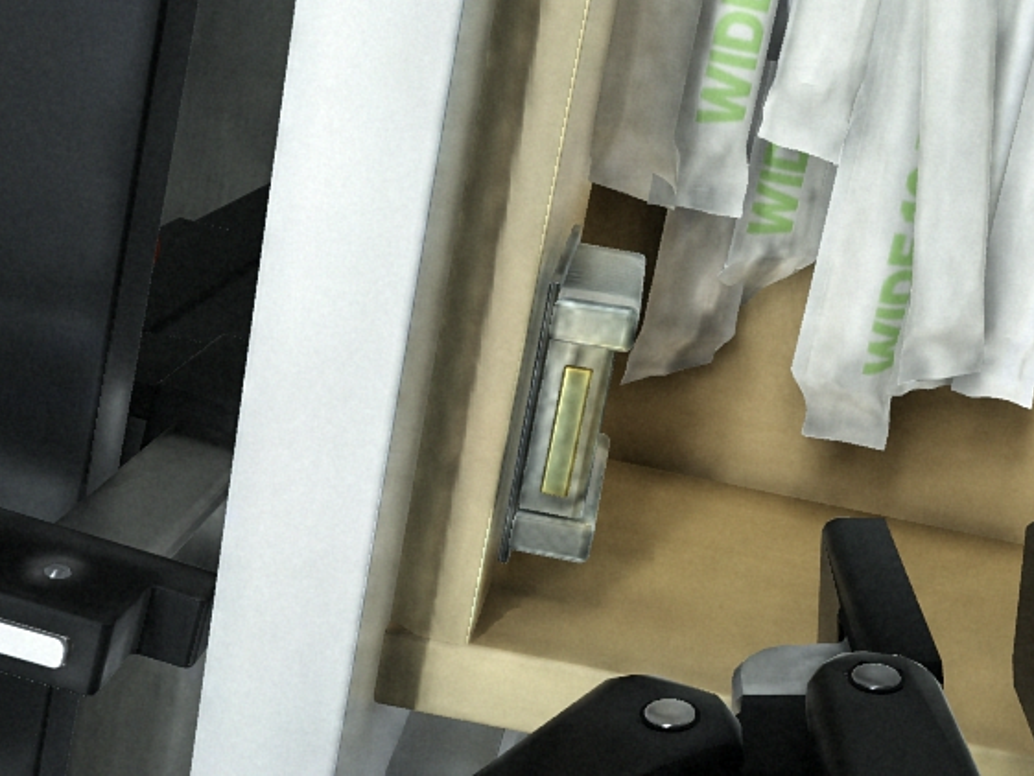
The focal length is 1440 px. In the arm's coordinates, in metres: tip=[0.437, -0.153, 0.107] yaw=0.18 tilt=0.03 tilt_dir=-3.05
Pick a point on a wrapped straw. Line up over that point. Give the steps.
Wrapped straw: at (942, 266)
Where the gripper would land: (876, 394)
Error right in the picture ≈ 0.009 m
Error up in the picture ≈ 0.025 m
Picture right, in the arm's axes = (cos(yaw), sin(yaw)) = (cos(0.18), sin(0.18)) = (0.984, 0.179)
Picture up, in the arm's axes = (-sin(yaw), cos(yaw)) = (-0.179, 0.984)
Move = error right × picture right + error up × picture up = 0.009 × (0.984, 0.179) + 0.025 × (-0.179, 0.984) = (0.004, 0.026) m
Target = tip + move = (0.437, -0.153) + (0.004, 0.026) = (0.441, -0.127) m
Length of the move = √(0.004² + 0.026²) = 0.026 m
Lined up before the move (within 0.02 m)? 0.026 ≥ 0.02, so no
